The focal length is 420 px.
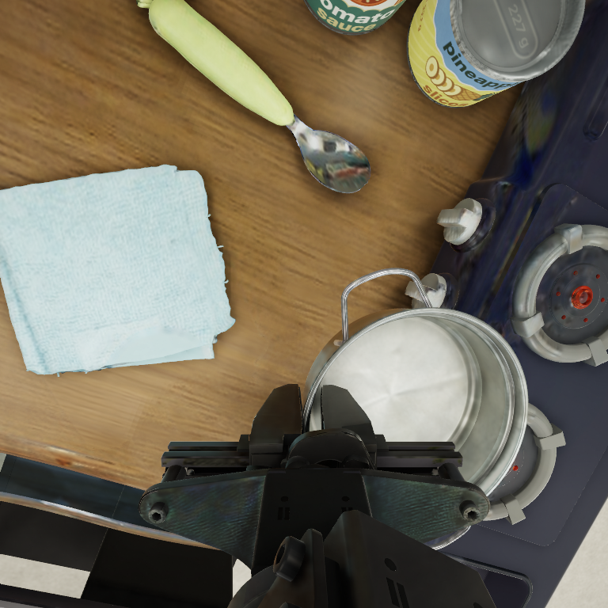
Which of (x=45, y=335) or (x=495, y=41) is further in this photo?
(x=45, y=335)

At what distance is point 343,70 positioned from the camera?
24.4 cm

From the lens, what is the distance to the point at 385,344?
0.652 feet

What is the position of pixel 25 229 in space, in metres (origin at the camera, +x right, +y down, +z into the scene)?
(-0.150, -0.040, 0.229)

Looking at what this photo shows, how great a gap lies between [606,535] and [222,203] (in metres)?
1.60

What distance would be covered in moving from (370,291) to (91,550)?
863 millimetres

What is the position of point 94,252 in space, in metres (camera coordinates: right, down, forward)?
(-0.117, -0.029, 0.237)

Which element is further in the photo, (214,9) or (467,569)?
(214,9)

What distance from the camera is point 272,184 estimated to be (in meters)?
0.25

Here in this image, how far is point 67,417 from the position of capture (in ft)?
0.85

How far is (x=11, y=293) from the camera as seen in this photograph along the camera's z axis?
0.23 metres

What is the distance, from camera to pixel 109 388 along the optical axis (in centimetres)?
26.0

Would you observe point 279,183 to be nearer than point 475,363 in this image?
No

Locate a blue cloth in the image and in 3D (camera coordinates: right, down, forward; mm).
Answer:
[140,286], at (-94, -10, 245)

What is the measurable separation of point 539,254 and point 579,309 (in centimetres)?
4.5

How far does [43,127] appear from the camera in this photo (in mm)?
225

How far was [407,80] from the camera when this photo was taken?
25.1 cm

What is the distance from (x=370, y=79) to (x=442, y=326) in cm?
15.2
